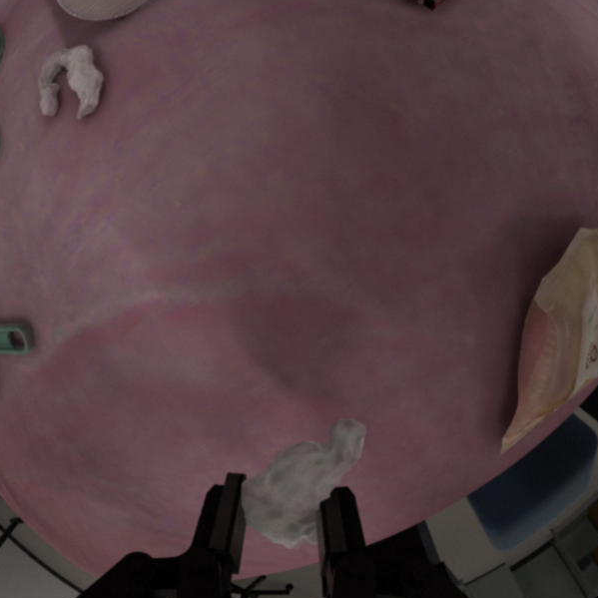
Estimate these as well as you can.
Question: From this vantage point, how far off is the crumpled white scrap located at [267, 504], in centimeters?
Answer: 8.4 cm

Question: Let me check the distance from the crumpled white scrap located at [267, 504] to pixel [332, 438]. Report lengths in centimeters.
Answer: 3.3 cm

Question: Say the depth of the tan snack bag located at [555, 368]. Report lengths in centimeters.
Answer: 10.8 cm

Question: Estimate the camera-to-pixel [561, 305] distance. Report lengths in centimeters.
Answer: 10.1 cm

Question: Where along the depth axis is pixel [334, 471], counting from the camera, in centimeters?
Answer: 8.7 cm

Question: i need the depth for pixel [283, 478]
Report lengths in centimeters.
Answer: 8.5 cm

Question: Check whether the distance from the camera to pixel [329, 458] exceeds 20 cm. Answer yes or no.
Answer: no

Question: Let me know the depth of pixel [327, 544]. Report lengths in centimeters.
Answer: 6.9 cm

